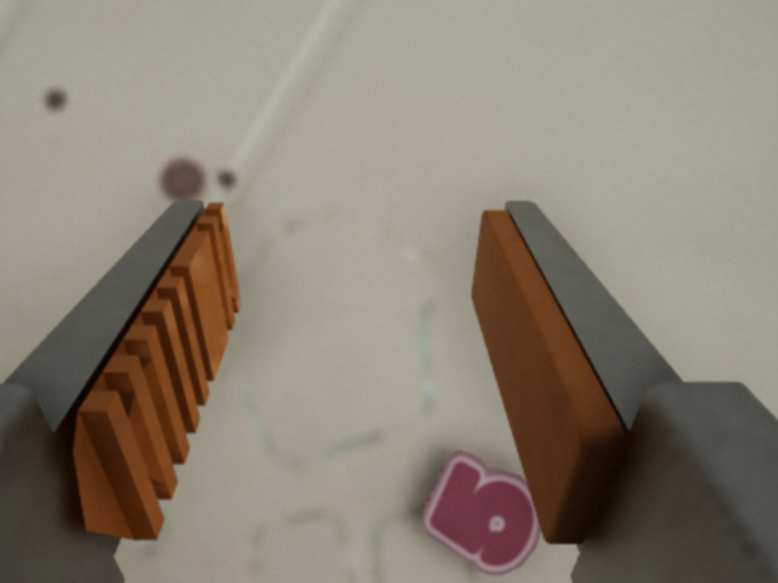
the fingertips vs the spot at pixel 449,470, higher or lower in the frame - higher
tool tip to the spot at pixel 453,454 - 5.5cm
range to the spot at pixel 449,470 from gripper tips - 5.7cm
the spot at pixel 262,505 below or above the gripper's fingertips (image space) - below
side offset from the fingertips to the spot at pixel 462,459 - right 2.1cm
